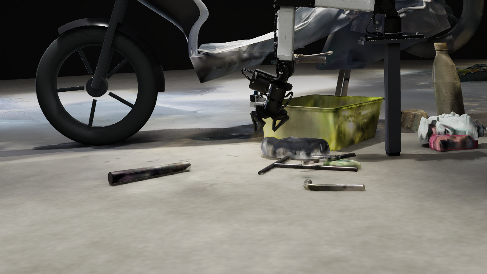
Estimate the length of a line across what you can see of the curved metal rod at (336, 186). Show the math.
Actual size: about 16.9 cm
Edge pixels: (303, 183), (364, 190)
Apparent size = sqrt((364 - 303)^2 + (190 - 183)^2) = 61 px
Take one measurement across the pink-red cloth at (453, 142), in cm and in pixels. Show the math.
Actual size: about 16.5 cm
Edge pixels: (429, 141), (477, 144)
Apparent size = sqrt((477 - 429)^2 + (144 - 141)^2) = 48 px
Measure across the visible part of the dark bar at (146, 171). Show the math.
Actual size: about 27.8 cm
Edge pixels: (108, 178), (190, 164)
Apparent size = sqrt((190 - 108)^2 + (178 - 164)^2) = 83 px
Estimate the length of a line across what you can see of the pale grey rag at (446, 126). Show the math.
Actual size: about 21.9 cm
Edge pixels: (418, 128), (482, 125)
Apparent size = sqrt((482 - 418)^2 + (128 - 125)^2) = 64 px
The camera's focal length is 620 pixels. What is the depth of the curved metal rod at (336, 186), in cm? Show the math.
Distance from the camera = focal length * actual size / apparent size = 620 * 16.9 / 61 = 171.8 cm
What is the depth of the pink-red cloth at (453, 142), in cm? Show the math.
Distance from the camera = focal length * actual size / apparent size = 620 * 16.5 / 48 = 213.1 cm
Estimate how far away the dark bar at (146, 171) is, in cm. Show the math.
Distance from the camera = focal length * actual size / apparent size = 620 * 27.8 / 83 = 207.7 cm
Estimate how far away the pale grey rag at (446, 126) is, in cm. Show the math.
Distance from the camera = focal length * actual size / apparent size = 620 * 21.9 / 64 = 212.2 cm
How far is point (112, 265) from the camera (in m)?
1.23
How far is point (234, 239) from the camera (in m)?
1.34
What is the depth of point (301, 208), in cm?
154.2
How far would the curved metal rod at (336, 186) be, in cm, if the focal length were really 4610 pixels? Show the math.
Distance from the camera = focal length * actual size / apparent size = 4610 * 16.9 / 61 = 1277.2 cm
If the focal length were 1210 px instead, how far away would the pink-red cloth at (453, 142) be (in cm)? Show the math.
Distance from the camera = focal length * actual size / apparent size = 1210 * 16.5 / 48 = 415.9 cm
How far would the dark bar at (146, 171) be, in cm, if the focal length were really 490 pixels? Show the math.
Distance from the camera = focal length * actual size / apparent size = 490 * 27.8 / 83 = 164.1 cm
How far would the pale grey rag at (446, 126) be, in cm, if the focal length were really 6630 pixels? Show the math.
Distance from the camera = focal length * actual size / apparent size = 6630 * 21.9 / 64 = 2268.7 cm
